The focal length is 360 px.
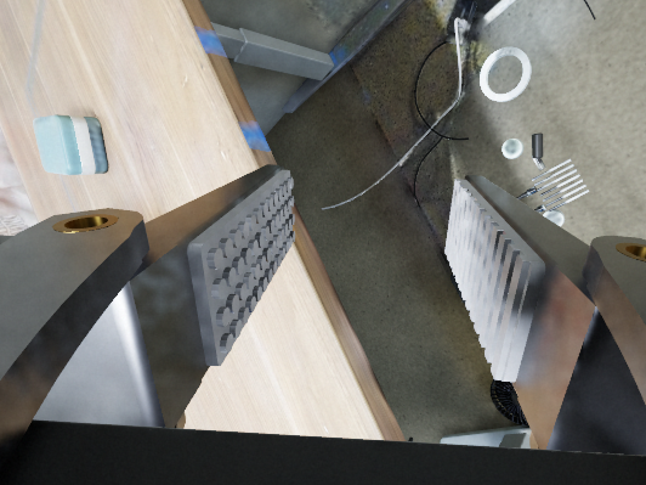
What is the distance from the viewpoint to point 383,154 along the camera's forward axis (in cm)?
125.0

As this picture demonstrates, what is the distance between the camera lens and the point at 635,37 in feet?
2.386

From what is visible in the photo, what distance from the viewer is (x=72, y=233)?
0.139 ft

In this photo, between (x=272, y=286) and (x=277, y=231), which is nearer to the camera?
(x=277, y=231)

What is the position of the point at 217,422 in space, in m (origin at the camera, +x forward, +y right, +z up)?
(0.494, -0.132, -0.236)

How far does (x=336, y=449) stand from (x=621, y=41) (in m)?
1.095

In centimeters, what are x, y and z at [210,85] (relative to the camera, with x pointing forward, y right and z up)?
(35.3, -9.8, 14.2)

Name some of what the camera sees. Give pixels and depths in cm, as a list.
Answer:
- small teal case [64,147]: 51.7 cm

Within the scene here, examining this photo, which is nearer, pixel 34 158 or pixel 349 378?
pixel 349 378

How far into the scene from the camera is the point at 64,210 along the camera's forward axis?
0.745 m

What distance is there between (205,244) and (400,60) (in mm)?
1255

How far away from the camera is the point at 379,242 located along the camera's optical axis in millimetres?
1334

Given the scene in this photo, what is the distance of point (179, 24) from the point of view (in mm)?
368

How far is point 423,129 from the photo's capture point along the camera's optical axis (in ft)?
3.696

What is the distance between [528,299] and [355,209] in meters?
1.346

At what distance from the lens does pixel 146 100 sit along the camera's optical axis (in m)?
0.442

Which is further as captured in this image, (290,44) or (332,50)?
(332,50)

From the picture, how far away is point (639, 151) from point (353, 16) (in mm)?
901
